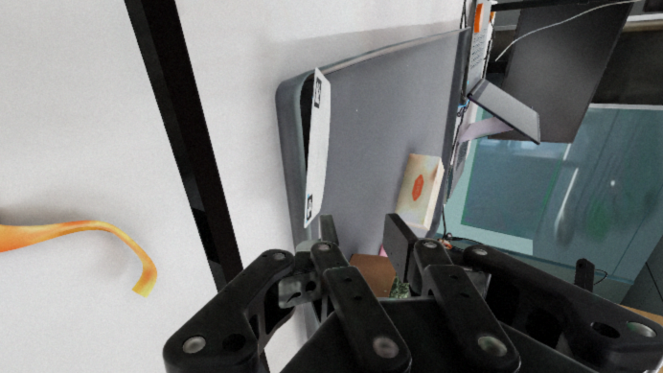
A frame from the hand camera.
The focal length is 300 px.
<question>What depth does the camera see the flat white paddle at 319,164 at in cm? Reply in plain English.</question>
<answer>In camera coordinates, the flat white paddle at 319,164 has a depth of 26.9 centimetres.</answer>
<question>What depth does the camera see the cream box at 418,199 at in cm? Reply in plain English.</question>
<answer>In camera coordinates, the cream box at 418,199 has a depth of 59.3 centimetres.</answer>
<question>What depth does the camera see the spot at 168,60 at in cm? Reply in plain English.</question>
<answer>In camera coordinates, the spot at 168,60 has a depth of 17.2 centimetres.</answer>
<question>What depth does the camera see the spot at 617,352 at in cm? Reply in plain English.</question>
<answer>In camera coordinates, the spot at 617,352 has a depth of 7.9 centimetres.</answer>
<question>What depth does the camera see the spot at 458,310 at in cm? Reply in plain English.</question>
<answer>In camera coordinates, the spot at 458,310 has a depth of 8.3 centimetres.</answer>
